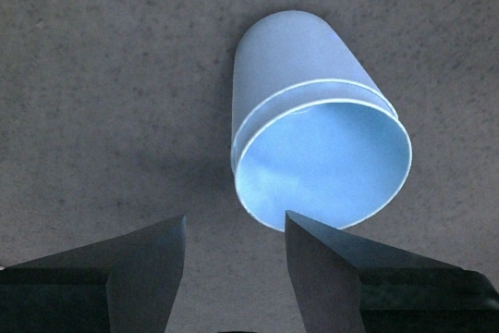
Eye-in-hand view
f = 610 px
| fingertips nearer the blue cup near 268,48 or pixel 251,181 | pixel 251,181 |
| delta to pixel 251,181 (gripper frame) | 0.8 cm to the right, then 2.9 cm down, then 9.2 cm forward |
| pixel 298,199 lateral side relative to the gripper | right |
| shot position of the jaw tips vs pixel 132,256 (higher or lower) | higher |
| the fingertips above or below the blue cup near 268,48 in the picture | below |
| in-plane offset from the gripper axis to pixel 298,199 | 3.1 cm to the right, then 4.2 cm down |
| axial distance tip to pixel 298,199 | 9.9 cm |
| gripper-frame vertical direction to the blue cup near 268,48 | up |
